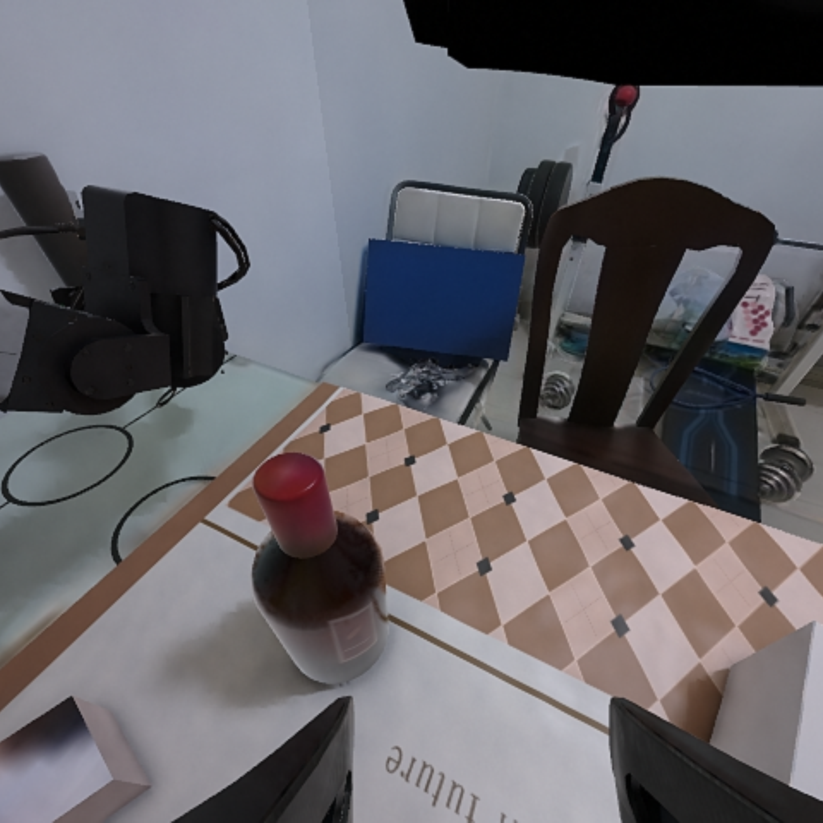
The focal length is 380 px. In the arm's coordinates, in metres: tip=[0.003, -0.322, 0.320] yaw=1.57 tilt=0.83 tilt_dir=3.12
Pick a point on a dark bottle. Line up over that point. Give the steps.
Dark bottle: pixel (331, 592)
Going straight down, the gripper lands at: (435, 803)
Offset right in the image ≈ -0.060 m
Offset up in the image ≈ 0.073 m
Image right, in the arm's axes = (cos(yaw), sin(yaw)) = (cos(1.57), sin(1.57)) = (0.001, 1.000)
Image up, in the arm's axes = (-sin(yaw), cos(yaw)) = (-1.000, 0.001)
Move = offset right × image right + offset up × image up = -0.060 × (0.001, 1.000) + 0.073 × (-1.000, 0.001) = (-0.073, -0.060) m
Goal = tip + move = (0.003, -0.322) + (-0.073, -0.060) = (-0.070, -0.382) m
Distance to move = √((-0.073)² + (-0.060)²) = 0.094 m
Lined up to begin with (within 0.02 m)? 0.094 ≥ 0.02, so no
